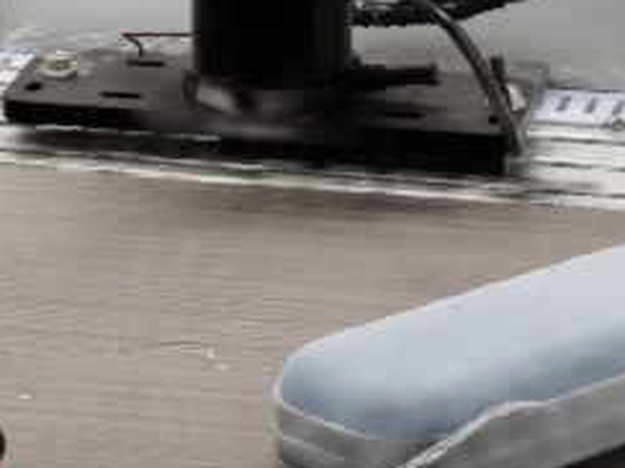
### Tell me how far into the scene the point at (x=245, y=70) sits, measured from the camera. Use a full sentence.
The depth of the point at (x=245, y=70) is 1.50 m.

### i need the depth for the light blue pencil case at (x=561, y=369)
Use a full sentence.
The light blue pencil case at (x=561, y=369) has a depth from the camera of 1.23 m.

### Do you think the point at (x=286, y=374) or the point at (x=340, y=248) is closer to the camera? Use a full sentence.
Measured from the camera, the closer of the point at (x=286, y=374) and the point at (x=340, y=248) is the point at (x=286, y=374).

